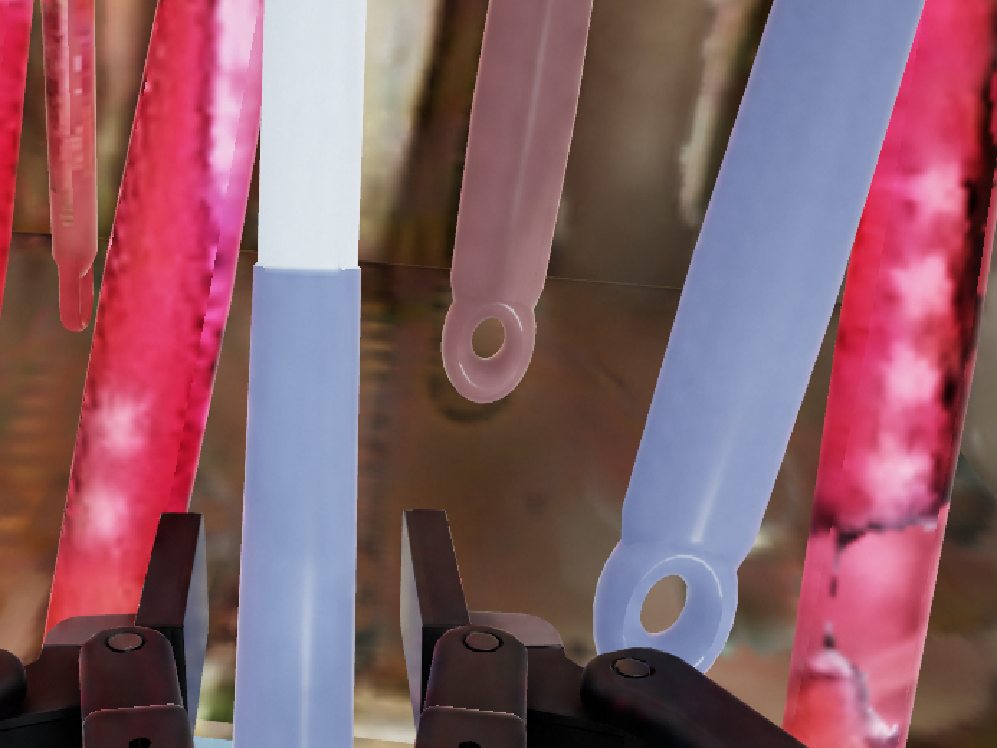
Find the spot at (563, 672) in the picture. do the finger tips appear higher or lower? higher
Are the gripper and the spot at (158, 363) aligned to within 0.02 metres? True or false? false
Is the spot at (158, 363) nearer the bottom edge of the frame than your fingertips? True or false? false
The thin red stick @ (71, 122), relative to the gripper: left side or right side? left
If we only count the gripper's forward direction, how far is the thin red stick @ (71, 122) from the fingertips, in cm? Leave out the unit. 17.0
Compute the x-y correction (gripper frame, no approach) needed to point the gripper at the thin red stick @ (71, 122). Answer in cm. 6.1 to the left, 4.5 up
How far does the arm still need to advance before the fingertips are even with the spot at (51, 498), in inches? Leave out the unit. 3.7
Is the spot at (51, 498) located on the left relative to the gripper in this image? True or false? true
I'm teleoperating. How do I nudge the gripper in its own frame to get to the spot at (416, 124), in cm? 3.9 to the right, 3.0 up, 27.2 forward
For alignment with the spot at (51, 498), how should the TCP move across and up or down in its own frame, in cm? 5.9 to the left, 2.9 down
